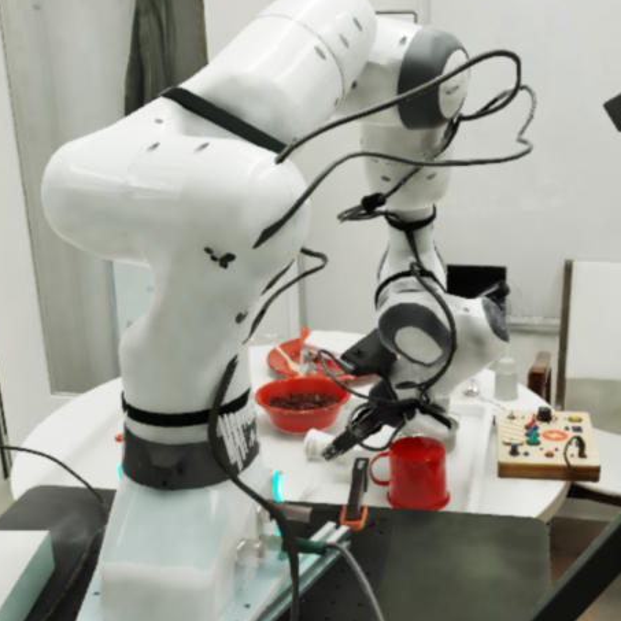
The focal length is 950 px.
Say the depth of the red bowl seen at (324, 418). Answer in a sentence. It's roughly 1.55 meters from the lens.
please estimate depth for the surface at (222, 22)
Tell me briefly. 2.41 meters or so.
Would you say the surface at (510, 495) or the surface at (598, 348) is farther from the camera? Answer in a sentence. The surface at (598, 348) is farther.
What is the distance between the camera and the surface at (233, 302)? Answer in a sentence. That's 0.75 meters.
In this image, is the surface at (270, 55) over 1 meter away from the camera? (yes/no) no
